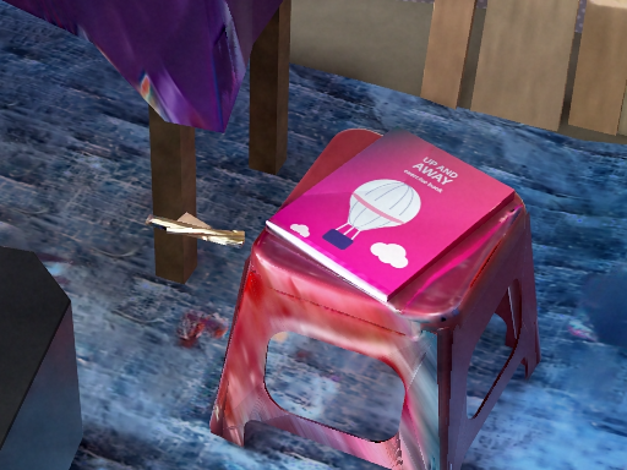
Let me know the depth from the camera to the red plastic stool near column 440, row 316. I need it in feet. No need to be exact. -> ~5 ft.
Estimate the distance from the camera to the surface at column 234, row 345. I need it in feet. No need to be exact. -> ~6 ft.
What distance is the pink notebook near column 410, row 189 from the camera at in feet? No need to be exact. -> ~6 ft.
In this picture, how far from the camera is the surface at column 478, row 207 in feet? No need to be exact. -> ~6 ft.
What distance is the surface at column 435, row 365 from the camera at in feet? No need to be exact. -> ~5 ft.
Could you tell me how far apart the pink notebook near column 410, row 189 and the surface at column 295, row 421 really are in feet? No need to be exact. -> ~1 ft.
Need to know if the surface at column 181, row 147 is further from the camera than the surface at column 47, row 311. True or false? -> True.
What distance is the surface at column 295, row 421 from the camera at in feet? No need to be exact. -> ~6 ft.
